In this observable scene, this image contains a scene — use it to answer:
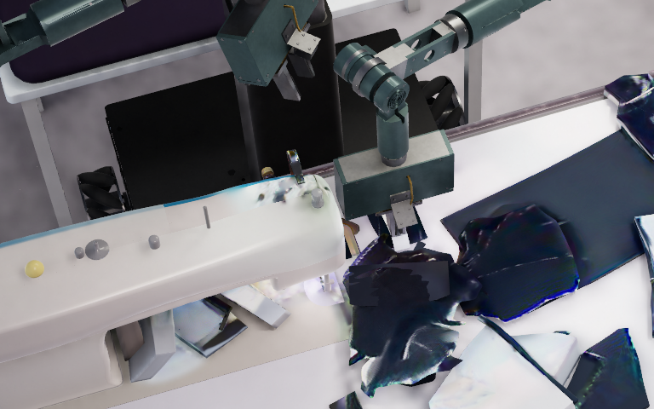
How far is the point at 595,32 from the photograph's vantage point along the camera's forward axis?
3.72 metres

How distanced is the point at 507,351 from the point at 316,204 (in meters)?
0.32

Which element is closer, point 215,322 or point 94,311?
point 94,311

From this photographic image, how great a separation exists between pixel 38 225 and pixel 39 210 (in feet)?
0.11

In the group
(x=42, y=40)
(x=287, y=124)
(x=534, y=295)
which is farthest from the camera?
(x=287, y=124)

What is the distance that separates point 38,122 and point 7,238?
452 millimetres

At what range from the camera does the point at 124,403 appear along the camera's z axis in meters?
2.46

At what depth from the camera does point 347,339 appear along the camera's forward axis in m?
2.49

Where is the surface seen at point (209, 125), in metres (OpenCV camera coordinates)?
(-0.206, -0.139, 3.315)

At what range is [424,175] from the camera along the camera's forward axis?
244.3 centimetres

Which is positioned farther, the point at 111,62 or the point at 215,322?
the point at 111,62

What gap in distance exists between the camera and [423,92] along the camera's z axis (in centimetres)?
345.1

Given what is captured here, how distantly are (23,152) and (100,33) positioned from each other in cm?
64.0

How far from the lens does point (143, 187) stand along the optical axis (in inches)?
127.85

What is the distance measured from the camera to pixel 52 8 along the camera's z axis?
214.6 cm

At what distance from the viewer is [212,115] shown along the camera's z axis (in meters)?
3.33

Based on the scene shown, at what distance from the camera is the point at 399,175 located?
2427 millimetres

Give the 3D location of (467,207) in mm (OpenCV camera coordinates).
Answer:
(193, 4, 2596)

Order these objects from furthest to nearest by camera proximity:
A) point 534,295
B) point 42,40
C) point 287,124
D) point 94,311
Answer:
point 287,124 → point 534,295 → point 94,311 → point 42,40

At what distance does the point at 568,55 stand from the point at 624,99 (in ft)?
3.42

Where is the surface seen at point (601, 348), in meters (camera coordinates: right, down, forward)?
(0.358, 0.187, 2.455)

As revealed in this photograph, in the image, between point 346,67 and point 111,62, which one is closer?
point 346,67

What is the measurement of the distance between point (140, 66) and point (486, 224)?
76.2 cm
